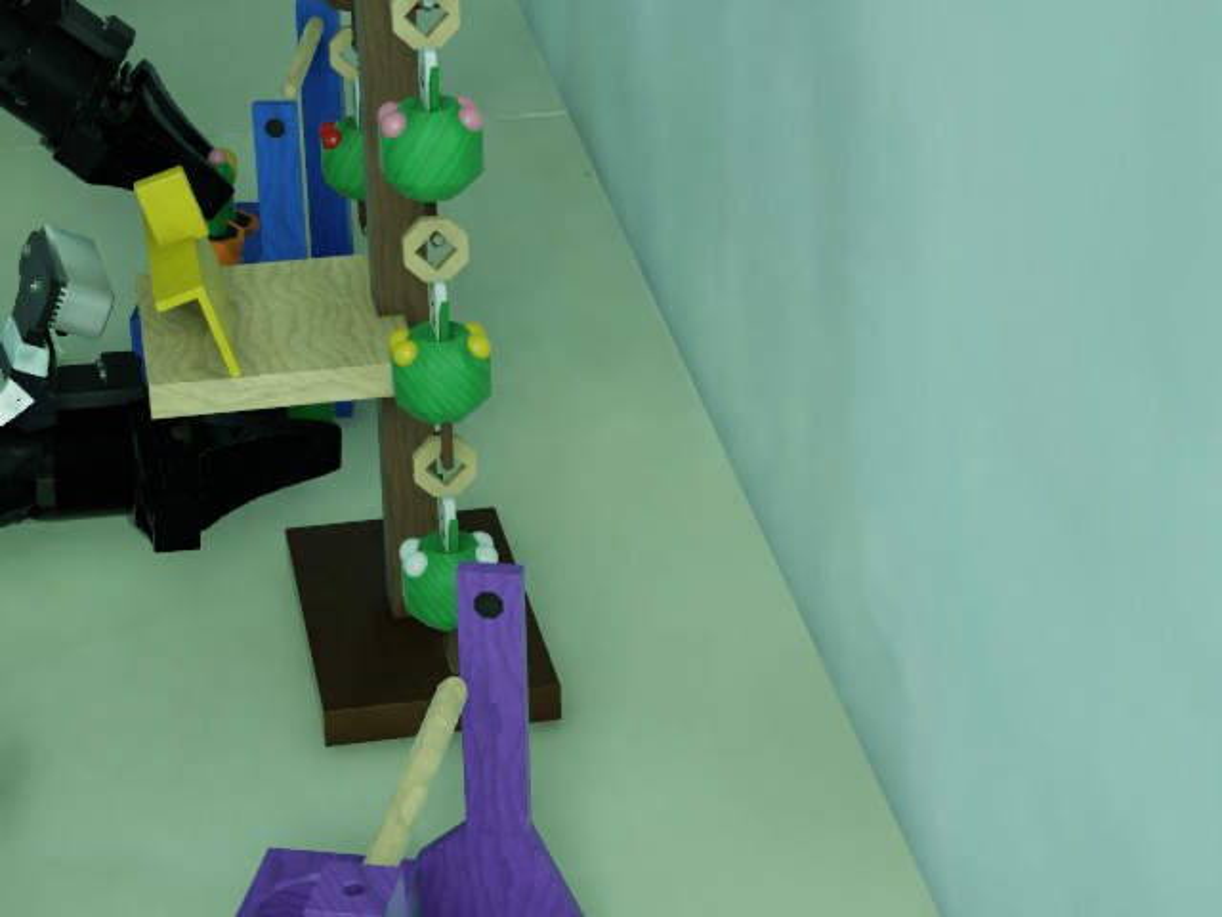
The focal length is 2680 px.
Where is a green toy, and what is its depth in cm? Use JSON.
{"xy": [443, 369], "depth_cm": 99.2}
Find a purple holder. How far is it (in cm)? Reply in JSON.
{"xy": [495, 858], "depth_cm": 94.2}
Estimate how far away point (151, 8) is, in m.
2.101
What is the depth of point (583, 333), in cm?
151.1
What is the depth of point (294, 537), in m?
1.251
